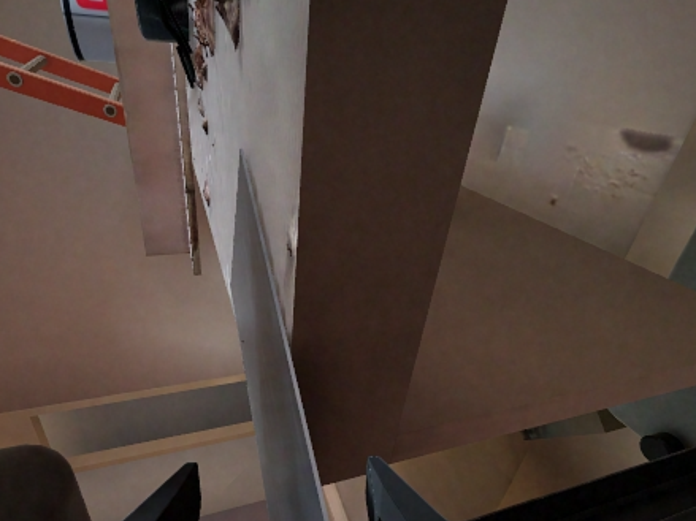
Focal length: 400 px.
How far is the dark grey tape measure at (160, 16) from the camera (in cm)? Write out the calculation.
Actual size ~ 4.0 cm
Endpoints: (138, 19), (188, 14)
Size in pixels = sqrt((188 - 138)**2 + (19 - 14)**2) = 50 px
Depth = focal length * actual size / size in pixels = 400 * 4.0 / 50 = 32.0 cm
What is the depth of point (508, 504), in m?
1.112
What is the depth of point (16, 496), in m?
0.149
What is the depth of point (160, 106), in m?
0.563
